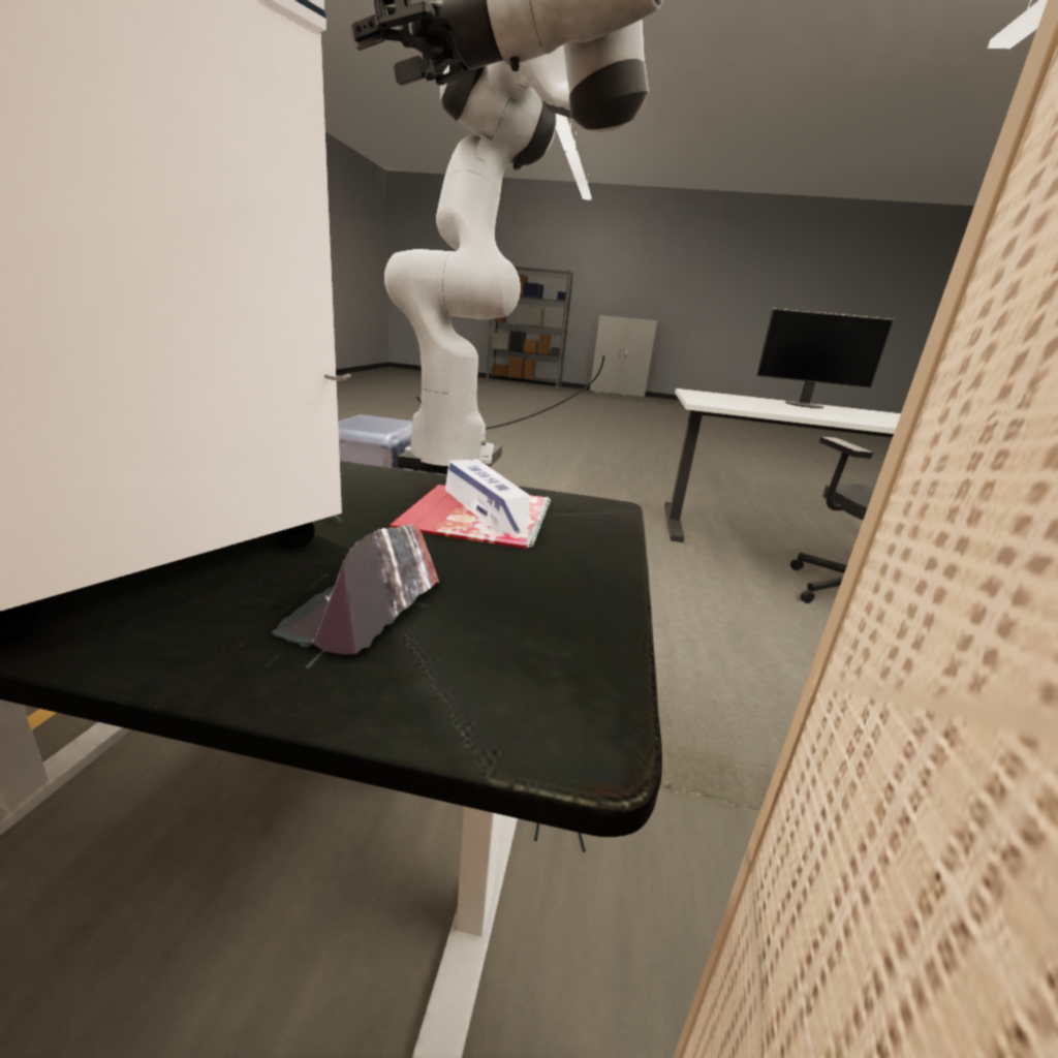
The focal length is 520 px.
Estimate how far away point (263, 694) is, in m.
0.424
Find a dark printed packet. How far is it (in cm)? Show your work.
Pixel: (369, 573)
Edge pixels: (338, 573), (385, 623)
Size in pixels = sqrt((385 - 338)^2 + (623 - 573)^2) = 69 px
True size: about 6.9 cm
Depth = focal length * true size / size in pixels = 520 * 6.9 / 69 = 52.0 cm
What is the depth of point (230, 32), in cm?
44.4
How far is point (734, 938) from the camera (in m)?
0.483
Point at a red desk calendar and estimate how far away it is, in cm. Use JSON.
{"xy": [434, 511], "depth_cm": 82.7}
